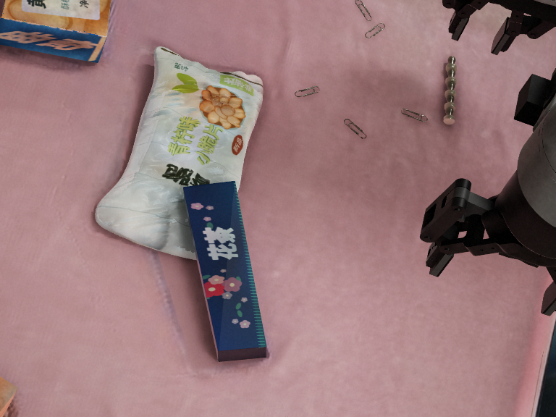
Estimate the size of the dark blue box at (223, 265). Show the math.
True size ~ 16.6 cm
Endpoints: (208, 184), (242, 359)
Size in pixels = sqrt((242 - 208)**2 + (359 - 184)**2) = 178 px
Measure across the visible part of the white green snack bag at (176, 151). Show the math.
True size ~ 10.6 cm
Endpoints: (136, 137), (240, 175)
Size in pixels = sqrt((240 - 136)**2 + (175 - 137)**2) = 111 px
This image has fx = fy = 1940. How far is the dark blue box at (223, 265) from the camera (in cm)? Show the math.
Depth = focal length * true size / size in pixels = 1940 * 16.6 / 178 = 180.9 cm
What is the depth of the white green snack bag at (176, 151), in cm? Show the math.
Depth = focal length * true size / size in pixels = 1940 * 10.6 / 111 = 185.3 cm
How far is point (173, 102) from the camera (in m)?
1.83
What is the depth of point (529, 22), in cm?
189.7
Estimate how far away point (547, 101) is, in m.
1.35
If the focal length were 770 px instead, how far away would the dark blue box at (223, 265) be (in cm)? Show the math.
Depth = focal length * true size / size in pixels = 770 * 16.6 / 178 = 71.8 cm
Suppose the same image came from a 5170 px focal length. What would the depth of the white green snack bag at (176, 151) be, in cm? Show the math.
Depth = focal length * true size / size in pixels = 5170 * 10.6 / 111 = 493.7 cm
